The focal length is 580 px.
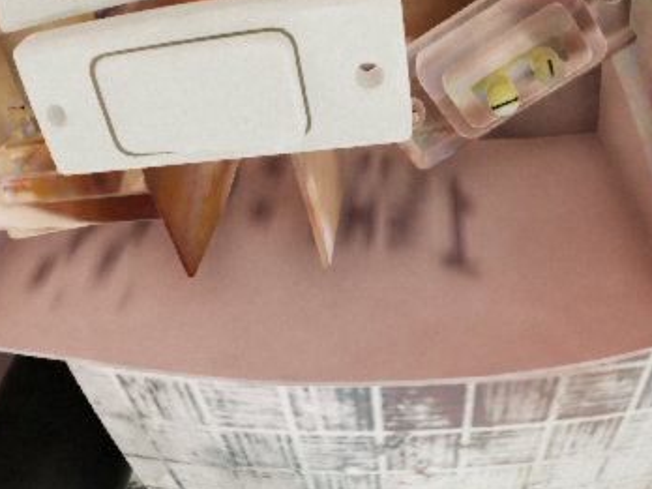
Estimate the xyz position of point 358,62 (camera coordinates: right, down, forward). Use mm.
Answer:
(4, -23, 71)

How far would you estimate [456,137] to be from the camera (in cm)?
11.5

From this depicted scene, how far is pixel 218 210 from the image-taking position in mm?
123

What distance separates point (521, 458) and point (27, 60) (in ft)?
0.767

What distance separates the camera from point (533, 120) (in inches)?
5.09

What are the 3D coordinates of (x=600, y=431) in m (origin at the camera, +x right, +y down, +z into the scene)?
(0.111, 0.083, 0.218)

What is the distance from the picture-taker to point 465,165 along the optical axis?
12.7 centimetres

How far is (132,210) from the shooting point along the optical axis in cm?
10.0

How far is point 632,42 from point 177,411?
206 millimetres

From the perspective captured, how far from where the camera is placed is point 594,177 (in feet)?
0.388

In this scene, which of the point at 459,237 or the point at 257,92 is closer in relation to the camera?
the point at 257,92

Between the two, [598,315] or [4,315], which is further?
[4,315]

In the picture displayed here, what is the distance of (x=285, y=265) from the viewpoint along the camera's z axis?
11.3 cm

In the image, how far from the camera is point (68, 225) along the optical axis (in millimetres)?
106

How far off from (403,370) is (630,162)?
0.064 meters

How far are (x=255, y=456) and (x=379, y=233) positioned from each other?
0.165 m
